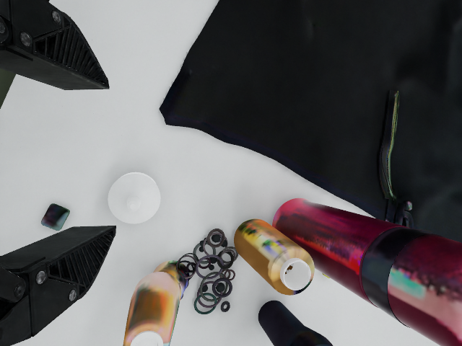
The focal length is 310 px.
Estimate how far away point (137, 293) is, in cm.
27.3
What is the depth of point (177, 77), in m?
0.341
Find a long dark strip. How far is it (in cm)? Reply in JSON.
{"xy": [391, 112], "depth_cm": 41.6}
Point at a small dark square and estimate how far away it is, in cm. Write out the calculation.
Pixel: (56, 213)
Edge pixels: (49, 228), (60, 206)
Size in pixels = √((60 − 49)² + (228 − 206)²) = 25 px
True size ≈ 2.5 cm
Depth = focal length × true size ÷ size in pixels = 310 × 2.5 ÷ 25 = 31.0 cm
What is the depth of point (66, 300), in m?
0.131
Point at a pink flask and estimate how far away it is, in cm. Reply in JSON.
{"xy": [368, 256], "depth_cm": 22.8}
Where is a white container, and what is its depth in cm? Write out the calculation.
Pixel: (126, 198)
Edge pixels: (110, 210), (157, 186)
Size in pixels = √((157 − 110)² + (210 − 186)²) = 53 px
True size ≈ 4.9 cm
Depth = focal length × true size ÷ size in pixels = 310 × 4.9 ÷ 53 = 28.7 cm
